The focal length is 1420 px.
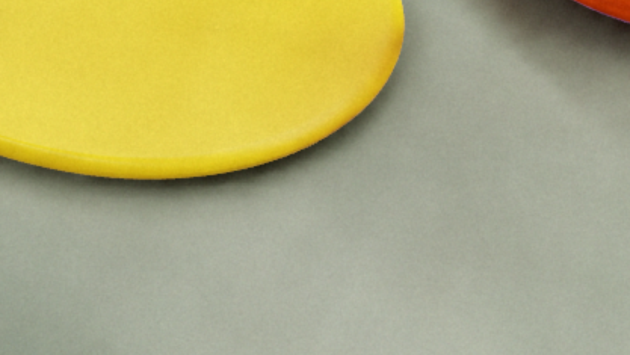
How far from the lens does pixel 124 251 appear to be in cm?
14.5

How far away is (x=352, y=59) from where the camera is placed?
16.0 centimetres

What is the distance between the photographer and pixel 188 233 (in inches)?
5.79

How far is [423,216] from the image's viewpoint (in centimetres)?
15.0

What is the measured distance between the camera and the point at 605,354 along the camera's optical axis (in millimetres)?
139

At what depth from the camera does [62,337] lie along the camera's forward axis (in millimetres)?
138

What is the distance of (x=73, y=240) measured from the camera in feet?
0.478

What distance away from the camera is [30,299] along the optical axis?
140 mm

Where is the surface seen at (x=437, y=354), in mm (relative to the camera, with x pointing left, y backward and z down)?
(-12, -138, 17)

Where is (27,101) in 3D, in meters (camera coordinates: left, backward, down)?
(0.030, -0.153, -0.008)

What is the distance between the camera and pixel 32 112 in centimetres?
15.2
